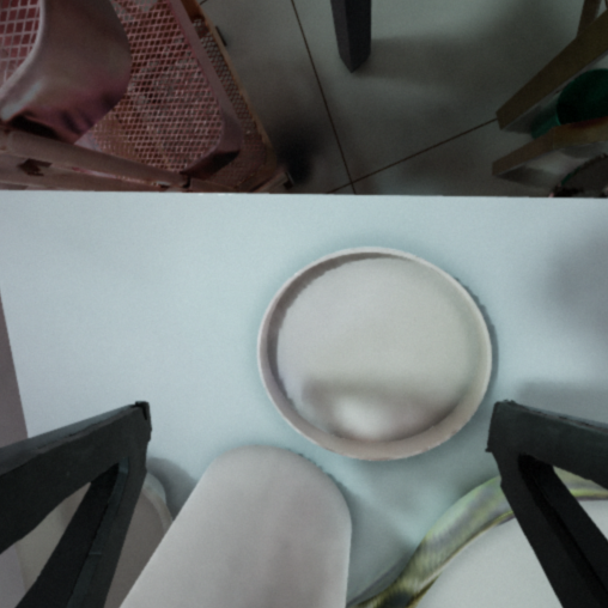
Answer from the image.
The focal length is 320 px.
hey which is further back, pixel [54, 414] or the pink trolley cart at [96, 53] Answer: the pink trolley cart at [96, 53]
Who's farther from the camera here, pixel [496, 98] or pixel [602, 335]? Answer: pixel [496, 98]
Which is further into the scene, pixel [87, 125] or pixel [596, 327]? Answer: pixel [87, 125]
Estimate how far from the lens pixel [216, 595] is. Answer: approximately 3.6 in
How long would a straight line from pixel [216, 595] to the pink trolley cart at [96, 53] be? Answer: approximately 14.6 in
